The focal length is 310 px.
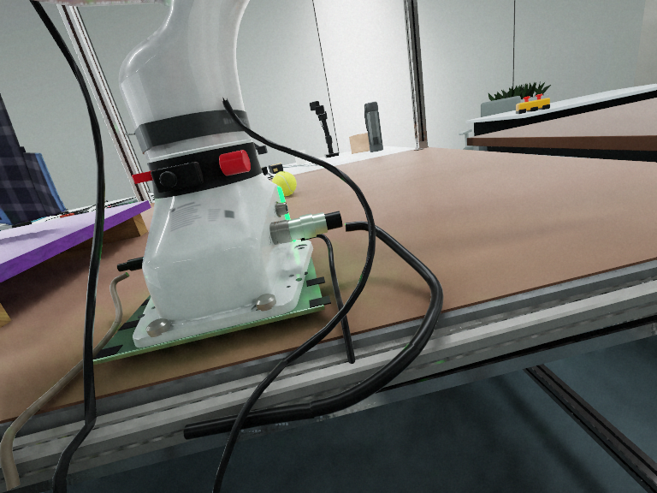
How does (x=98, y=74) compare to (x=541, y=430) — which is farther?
(x=98, y=74)

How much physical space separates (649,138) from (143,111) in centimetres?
100.8

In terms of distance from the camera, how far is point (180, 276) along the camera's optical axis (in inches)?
9.71

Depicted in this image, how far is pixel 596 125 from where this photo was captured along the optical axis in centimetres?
100.3

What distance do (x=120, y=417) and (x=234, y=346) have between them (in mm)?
88

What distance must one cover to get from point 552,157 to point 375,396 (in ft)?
2.34

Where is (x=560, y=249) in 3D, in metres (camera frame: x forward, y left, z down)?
(0.297, -0.225, 0.003)

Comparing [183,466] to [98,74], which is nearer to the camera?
[183,466]

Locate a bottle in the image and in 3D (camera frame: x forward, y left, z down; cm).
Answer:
[374,127], at (163.5, -24.4, -63.1)

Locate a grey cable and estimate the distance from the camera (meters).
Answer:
(12, 470), 0.192 meters

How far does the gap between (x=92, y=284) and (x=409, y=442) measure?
983 mm

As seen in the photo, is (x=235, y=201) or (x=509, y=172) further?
(x=509, y=172)

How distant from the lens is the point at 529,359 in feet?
0.84

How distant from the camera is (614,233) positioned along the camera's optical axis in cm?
30.7

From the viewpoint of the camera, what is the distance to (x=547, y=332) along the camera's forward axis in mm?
234

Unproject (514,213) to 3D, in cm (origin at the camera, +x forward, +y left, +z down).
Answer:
(40.9, -24.8, -4.4)

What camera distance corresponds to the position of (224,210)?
27.1 cm

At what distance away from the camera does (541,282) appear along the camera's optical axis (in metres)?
0.25

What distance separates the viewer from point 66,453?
0.601ft
